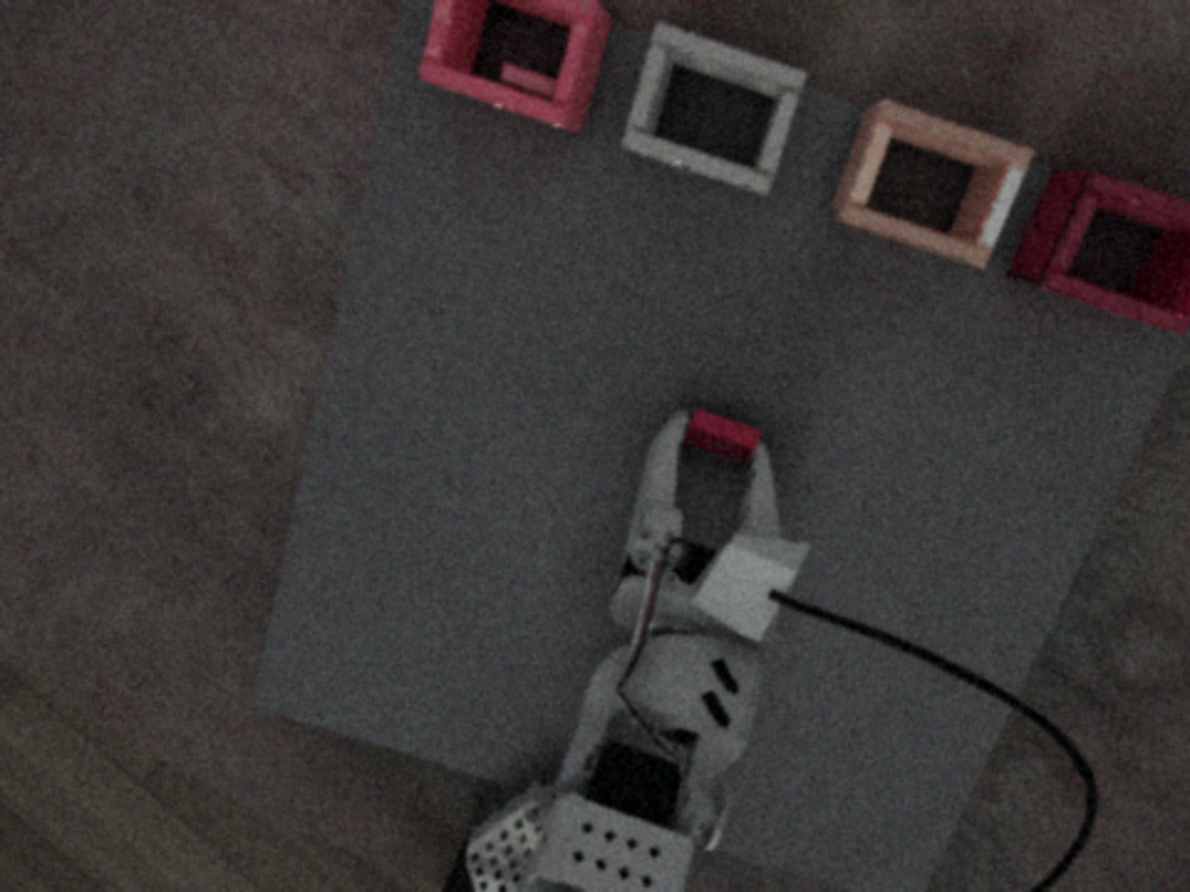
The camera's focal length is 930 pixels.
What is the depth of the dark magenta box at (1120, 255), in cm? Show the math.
True span ≈ 4.9 cm
Endpoints: (1103, 309), (1144, 186)
Apparent span = √((1144 - 1103)² + (309 - 186)²) = 130 px
Distance from the camera = focal length × true span / apparent span = 930 × 4.9 / 130 = 35.1 cm
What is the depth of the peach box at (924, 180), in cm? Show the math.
True span ≈ 6.7 cm
Endpoints: (850, 155), (1008, 209)
Apparent span = √((1008 - 850)² + (209 - 155)²) = 167 px
Distance from the camera = focal length × true span / apparent span = 930 × 6.7 / 167 = 37.3 cm
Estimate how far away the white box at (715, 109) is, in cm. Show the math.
True span ≈ 6.1 cm
Endpoints: (640, 84), (788, 133)
Apparent span = √((788 - 640)² + (133 - 84)²) = 156 px
Distance from the camera = focal length × true span / apparent span = 930 × 6.1 / 156 = 36.4 cm
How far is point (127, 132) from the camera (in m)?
0.432
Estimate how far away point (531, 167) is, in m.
0.421
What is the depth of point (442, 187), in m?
0.426
